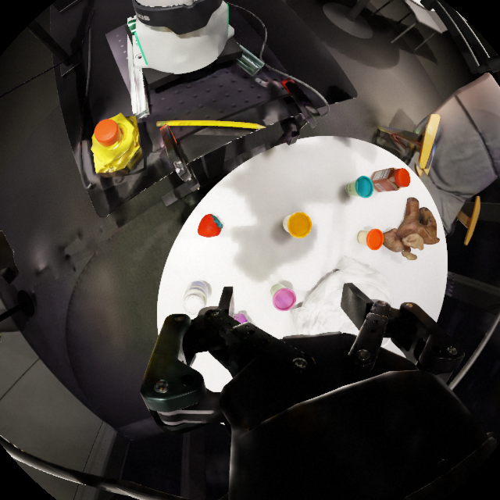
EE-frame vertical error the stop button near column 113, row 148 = up: 151 millimeters
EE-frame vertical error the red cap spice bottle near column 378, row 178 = up: 129 millimeters
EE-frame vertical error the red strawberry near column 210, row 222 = up: 23 millimeters
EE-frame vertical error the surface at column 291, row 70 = up: 344 millimeters
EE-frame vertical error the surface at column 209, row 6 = up: 329 millimeters
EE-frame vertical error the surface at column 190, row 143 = up: 167 millimeters
